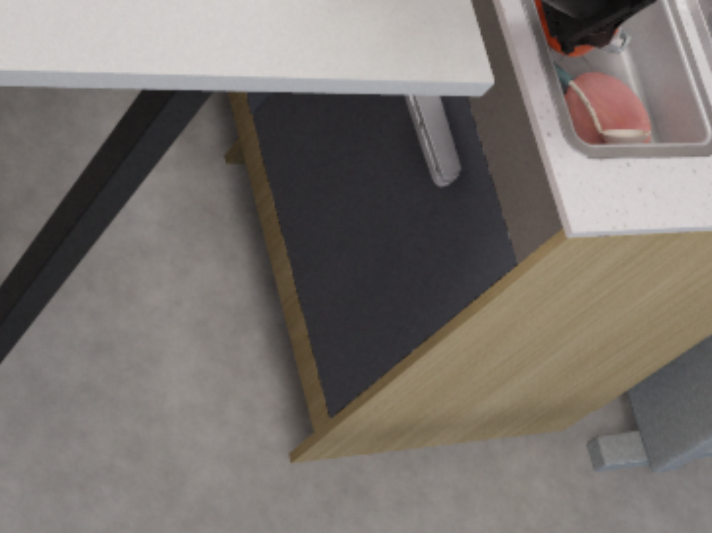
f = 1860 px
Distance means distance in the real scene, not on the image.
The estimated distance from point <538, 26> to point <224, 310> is 2.0 feet.
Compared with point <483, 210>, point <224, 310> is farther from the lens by 1.3 feet.
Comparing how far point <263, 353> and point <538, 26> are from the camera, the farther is point <263, 353>.
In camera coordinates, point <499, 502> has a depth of 7.2 feet.
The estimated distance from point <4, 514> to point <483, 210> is 2.0 feet.
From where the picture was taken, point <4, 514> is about 6.3 feet away.
